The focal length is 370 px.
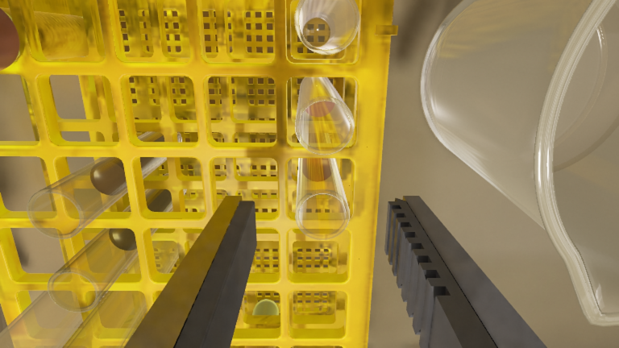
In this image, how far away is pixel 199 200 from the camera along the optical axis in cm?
16.4

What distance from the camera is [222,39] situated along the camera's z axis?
114 millimetres

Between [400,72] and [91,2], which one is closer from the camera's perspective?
[91,2]

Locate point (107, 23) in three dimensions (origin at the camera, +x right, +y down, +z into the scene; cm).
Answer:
(-4.6, -3.4, 8.4)

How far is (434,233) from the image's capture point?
6.6 cm

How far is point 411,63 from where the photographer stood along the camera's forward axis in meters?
0.150

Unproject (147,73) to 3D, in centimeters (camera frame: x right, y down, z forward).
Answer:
(-3.8, -2.4, 8.8)

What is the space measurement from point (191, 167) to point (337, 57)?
7.8 cm

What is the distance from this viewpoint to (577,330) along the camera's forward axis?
19.5cm

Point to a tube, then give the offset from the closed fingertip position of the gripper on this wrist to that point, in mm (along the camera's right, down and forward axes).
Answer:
(327,202), offset (2, -3, 19)

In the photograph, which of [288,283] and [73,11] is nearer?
[288,283]

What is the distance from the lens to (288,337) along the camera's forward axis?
0.114m

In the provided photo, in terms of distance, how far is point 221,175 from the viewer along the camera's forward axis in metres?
0.160

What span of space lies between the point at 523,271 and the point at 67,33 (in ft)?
0.686

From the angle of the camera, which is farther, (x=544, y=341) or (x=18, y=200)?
(x=544, y=341)

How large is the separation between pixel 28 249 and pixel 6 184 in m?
0.033

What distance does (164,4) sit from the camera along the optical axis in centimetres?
13.8

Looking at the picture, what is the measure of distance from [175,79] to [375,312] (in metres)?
0.145
